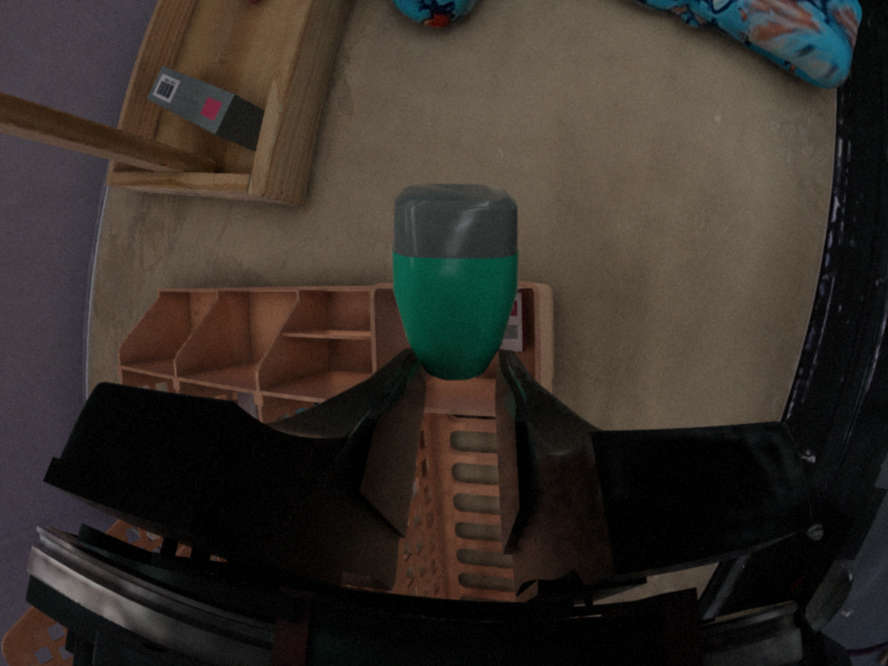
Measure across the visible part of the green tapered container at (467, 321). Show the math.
Physical size ≈ 3.3 cm
Opposite edges: (393, 282), (517, 282)
Size in pixels = 517 - 393 = 124 px
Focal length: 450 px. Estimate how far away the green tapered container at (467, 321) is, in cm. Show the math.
Depth = focal length * physical size / size in pixels = 450 * 3.3 / 124 = 12.0 cm
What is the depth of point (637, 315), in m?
0.278
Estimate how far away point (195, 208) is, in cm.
36.1
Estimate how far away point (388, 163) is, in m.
0.316
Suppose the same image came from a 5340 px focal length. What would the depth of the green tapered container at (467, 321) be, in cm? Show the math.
Depth = focal length * physical size / size in pixels = 5340 * 3.3 / 124 = 142.1 cm
